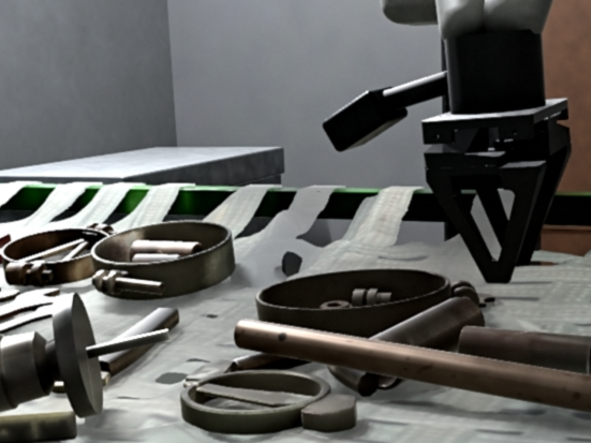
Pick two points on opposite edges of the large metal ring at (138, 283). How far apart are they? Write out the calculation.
Physical size ~ 12.7 cm
Edges: (93, 269), (233, 251)
Size in pixels = sqrt((233 - 93)**2 + (269 - 251)**2) = 141 px
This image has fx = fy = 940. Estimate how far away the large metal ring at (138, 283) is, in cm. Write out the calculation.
Depth = focal length * physical size / size in pixels = 940 * 12.7 / 141 = 84.7 cm
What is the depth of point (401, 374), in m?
0.55
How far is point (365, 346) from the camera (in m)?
0.56
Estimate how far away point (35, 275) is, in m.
0.85
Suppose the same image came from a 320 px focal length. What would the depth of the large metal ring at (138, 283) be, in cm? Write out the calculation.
Depth = focal length * physical size / size in pixels = 320 * 12.7 / 141 = 28.8 cm
